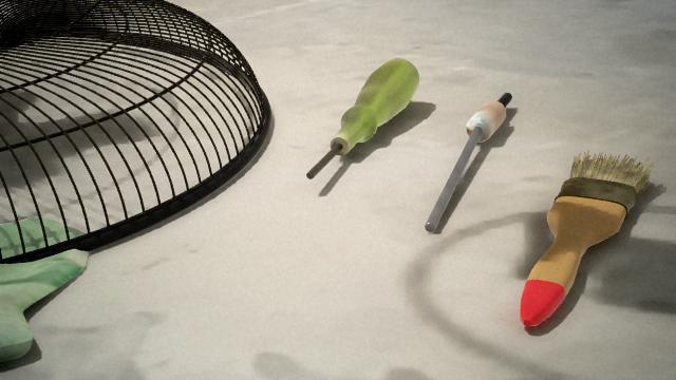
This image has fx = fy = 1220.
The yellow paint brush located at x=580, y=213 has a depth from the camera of 63.5 cm.
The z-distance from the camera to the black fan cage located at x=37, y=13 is 82.5 cm.
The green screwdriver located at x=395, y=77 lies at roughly 80.5 cm from the camera.
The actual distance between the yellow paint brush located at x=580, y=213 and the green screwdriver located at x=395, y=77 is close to 21.1 cm.
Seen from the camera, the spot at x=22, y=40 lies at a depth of 76.0 cm.
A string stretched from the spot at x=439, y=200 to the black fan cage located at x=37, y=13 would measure 32.9 cm.
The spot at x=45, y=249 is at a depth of 61.3 cm.
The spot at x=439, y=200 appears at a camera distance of 66.5 cm.
